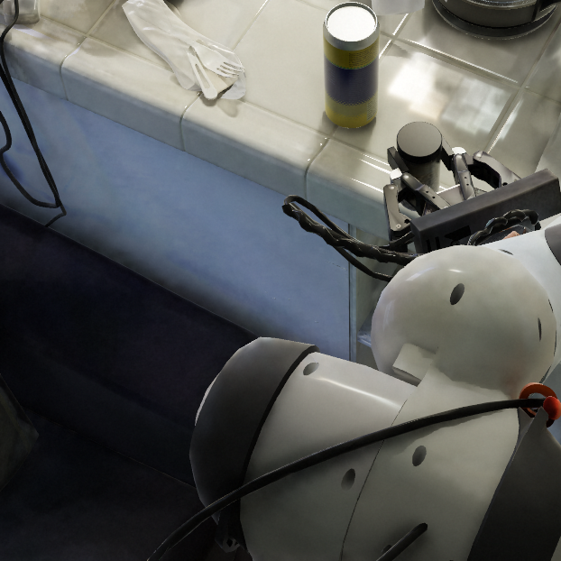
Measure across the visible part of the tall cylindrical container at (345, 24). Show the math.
Real span ≈ 5.6 cm
Edges: (324, 64), (378, 64)
Span in the image = 378 - 324 = 54 px
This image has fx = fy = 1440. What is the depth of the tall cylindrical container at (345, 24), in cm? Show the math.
Depth = focal length * real span / span in the image = 1440 * 5.6 / 54 = 149.3 cm
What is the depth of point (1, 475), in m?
1.79
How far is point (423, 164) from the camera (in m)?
1.38
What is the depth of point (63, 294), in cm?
180.2
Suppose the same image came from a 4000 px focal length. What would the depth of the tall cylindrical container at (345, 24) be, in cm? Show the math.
Depth = focal length * real span / span in the image = 4000 * 5.6 / 54 = 414.8 cm
